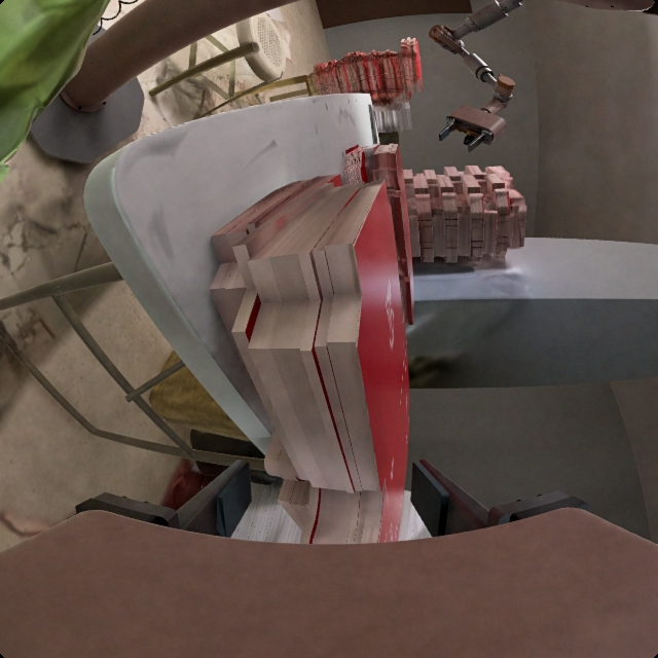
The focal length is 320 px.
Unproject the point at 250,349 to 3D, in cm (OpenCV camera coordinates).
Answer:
(-2.7, 0.7, 10.8)

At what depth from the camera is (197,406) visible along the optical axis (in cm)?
84.9

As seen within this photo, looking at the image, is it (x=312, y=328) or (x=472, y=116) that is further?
(x=472, y=116)

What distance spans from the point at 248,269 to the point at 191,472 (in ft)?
4.077

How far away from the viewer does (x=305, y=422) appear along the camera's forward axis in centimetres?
12.6

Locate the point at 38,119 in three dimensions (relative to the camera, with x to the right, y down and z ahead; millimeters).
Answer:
(-740, -533, 437)

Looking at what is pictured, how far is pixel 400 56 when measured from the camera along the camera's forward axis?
106.9 cm

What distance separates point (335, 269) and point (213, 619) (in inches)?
3.87

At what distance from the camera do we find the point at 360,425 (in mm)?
122

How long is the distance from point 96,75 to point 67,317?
0.670 meters

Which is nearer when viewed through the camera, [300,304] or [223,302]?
[300,304]

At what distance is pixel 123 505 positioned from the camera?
64mm

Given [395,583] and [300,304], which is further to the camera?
[300,304]

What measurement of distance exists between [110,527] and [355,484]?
0.129 metres

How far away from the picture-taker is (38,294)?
1.022 feet

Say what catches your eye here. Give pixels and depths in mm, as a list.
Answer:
- beige round stool [260, 50]: 749 mm

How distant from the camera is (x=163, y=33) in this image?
0.405 meters

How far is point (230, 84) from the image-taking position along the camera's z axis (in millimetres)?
1018
